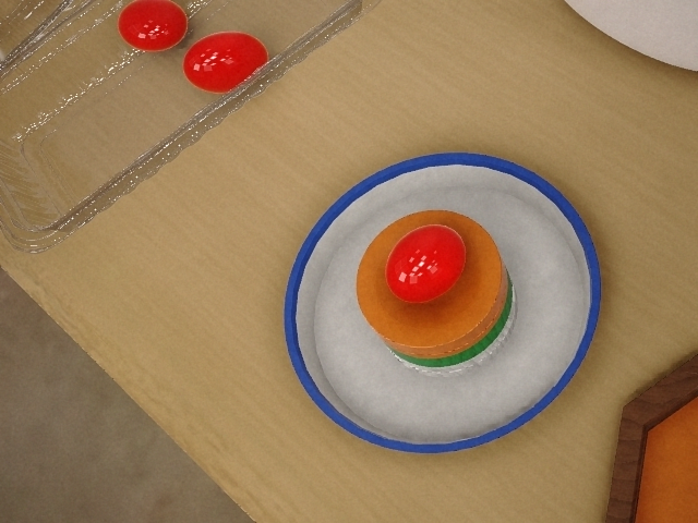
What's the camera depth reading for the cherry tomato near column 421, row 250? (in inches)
17.7

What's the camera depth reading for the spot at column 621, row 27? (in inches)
19.8

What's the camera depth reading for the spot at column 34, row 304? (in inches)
57.9

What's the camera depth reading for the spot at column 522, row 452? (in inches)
18.4

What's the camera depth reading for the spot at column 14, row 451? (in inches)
55.0

